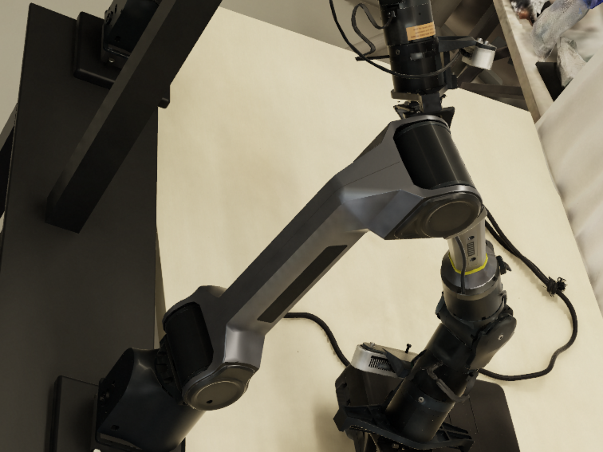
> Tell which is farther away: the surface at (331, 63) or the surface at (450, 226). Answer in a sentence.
I think the surface at (331, 63).
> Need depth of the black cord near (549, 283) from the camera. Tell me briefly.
About 204 cm.
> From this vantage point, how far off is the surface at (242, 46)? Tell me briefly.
Around 209 cm.
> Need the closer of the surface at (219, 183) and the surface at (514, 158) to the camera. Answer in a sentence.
The surface at (219, 183) is nearer the lens.
